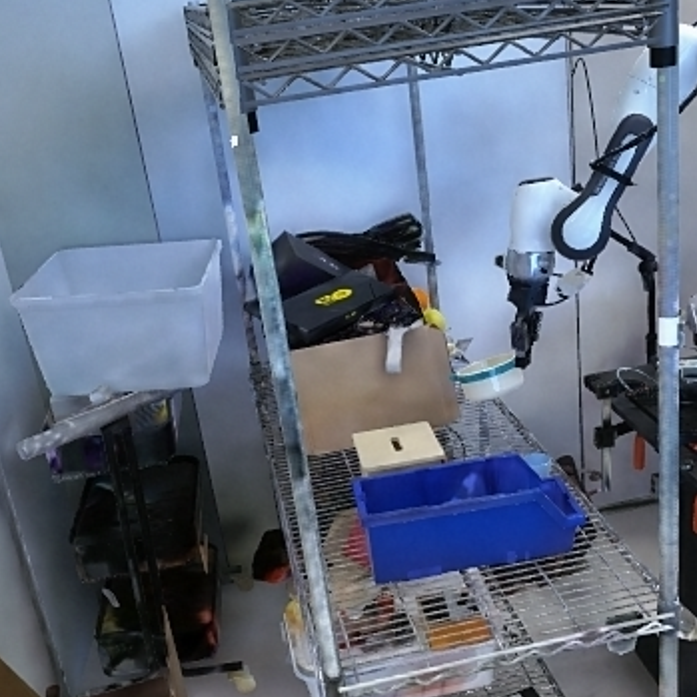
1. Can you tell how far pixel (524,524) is from the camera in cm? A rough figure will do. Use a full sentence.
Relative to the camera, pixel (524,524) sits at a depth of 153 centimeters.
2. Between the translucent plastic bin near (84,318) and the blue plastic bin near (492,506), what's the distance in cm? A rough figure will do. Use a full sentence.
The translucent plastic bin near (84,318) and the blue plastic bin near (492,506) are 106 centimeters apart.
3. Which is more close to camera, the blue plastic bin near (492,506) or pixel (326,376)? Use a full sentence.
Looking at the blue plastic bin near (492,506) and pixel (326,376), the camera sits closer to the blue plastic bin near (492,506).
4. Quick one: pixel (544,536) nearer the lens than pixel (16,640)? True or false?
true
5. What's the depth to the translucent plastic bin near (84,318) in cm? A rough figure will do. Use a full sentence.
From where the picture was taken, the translucent plastic bin near (84,318) is about 212 centimeters away.
6. How far off is pixel (646,484) from whoever took this picture in cm? A rough figure will do. Use a full sentence.
The z-distance from the camera to pixel (646,484) is 303 centimeters.
7. is the camera less than 500 centimeters away from pixel (154,384)
True or false?
true
